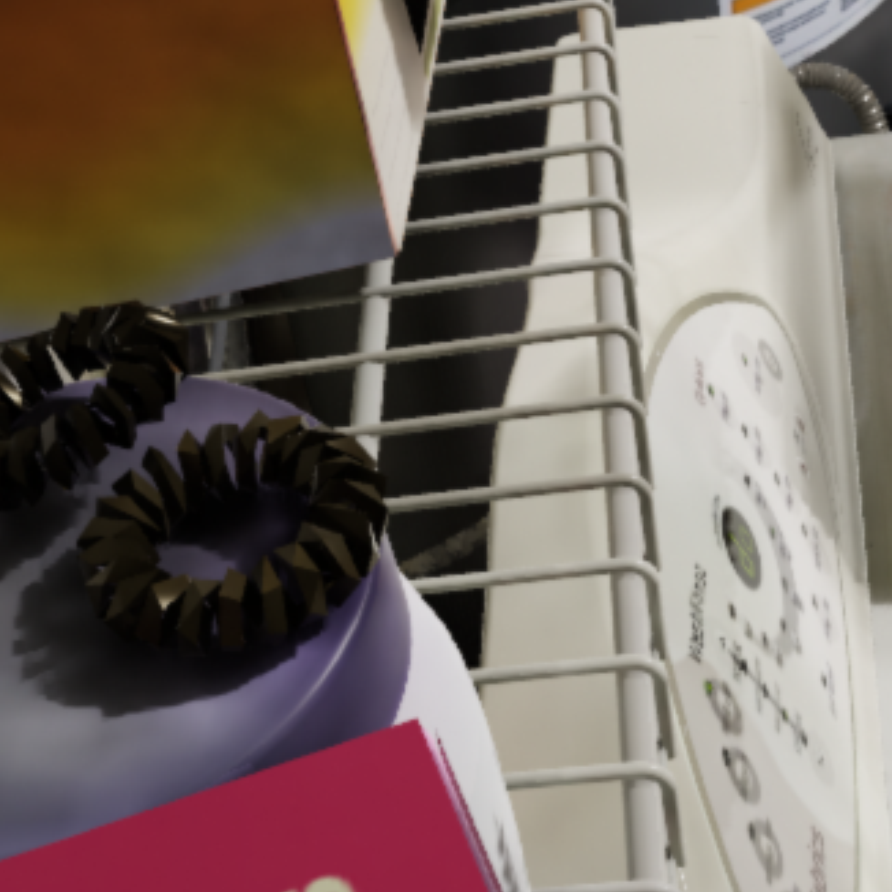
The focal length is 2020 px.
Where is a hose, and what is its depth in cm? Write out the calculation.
Pixel: (838, 86)
Edges: (801, 64), (885, 120)
Size in pixels = √((885 - 801)² + (120 - 64)²) = 101 px
True size ≈ 5.9 cm
Distance = focal length × true size / size in pixels = 2020 × 5.9 / 101 = 118.0 cm
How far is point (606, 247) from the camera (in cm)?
44.4
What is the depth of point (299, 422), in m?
0.249
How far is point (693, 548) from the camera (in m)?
0.651
